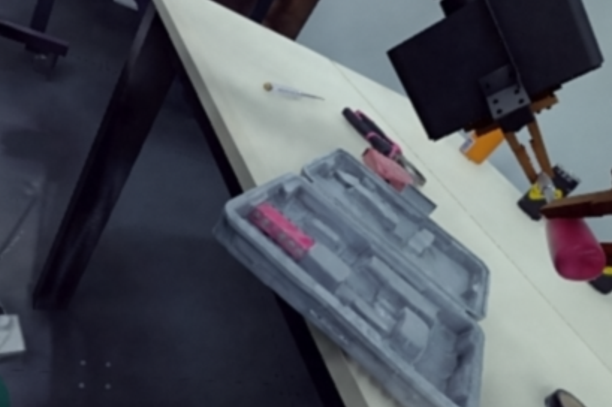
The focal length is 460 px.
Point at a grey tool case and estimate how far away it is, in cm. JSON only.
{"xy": [431, 285], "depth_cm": 35.8}
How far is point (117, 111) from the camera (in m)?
0.761
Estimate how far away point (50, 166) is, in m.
1.377
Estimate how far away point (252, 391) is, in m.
1.169
